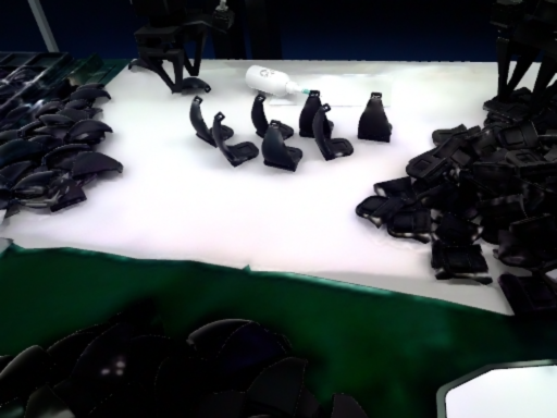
How wide is the white glue bottle at pixel (275, 78) where the fingers would close on it (cm)? Roughly is fine. Format: JSON
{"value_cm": 3}

I'm wondering how far the black cover at pixel (286, 383) is from the white glue bottle at pixel (275, 78). Answer in cm. Roughly is fine. Format: JSON
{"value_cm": 48}

the depth at the black cover at pixel (286, 383) (cm)? Roughly is fine. Format: JSON
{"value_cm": 36}

The white glue bottle at pixel (275, 78) — depth (cm)? Roughly is fine. Format: JSON
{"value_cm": 72}

